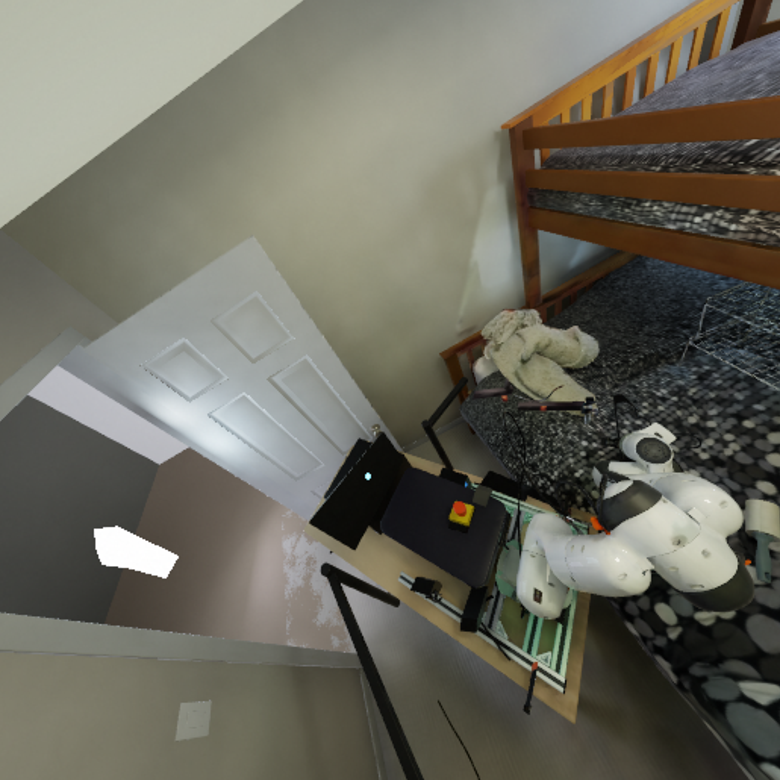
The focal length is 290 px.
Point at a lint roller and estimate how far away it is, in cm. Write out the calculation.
Pixel: (768, 529)
Edges: (763, 500), (763, 581)
Size in the image = 581 − 500 = 81 px
Actual size ≈ 23.4 cm
Depth = focal length × actual size ÷ size in the image = 290 × 23.4 ÷ 81 = 83.8 cm
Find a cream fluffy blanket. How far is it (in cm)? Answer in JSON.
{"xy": [527, 349], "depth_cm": 157.6}
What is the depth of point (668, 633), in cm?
90.3
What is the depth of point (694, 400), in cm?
116.0
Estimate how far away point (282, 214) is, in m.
1.257
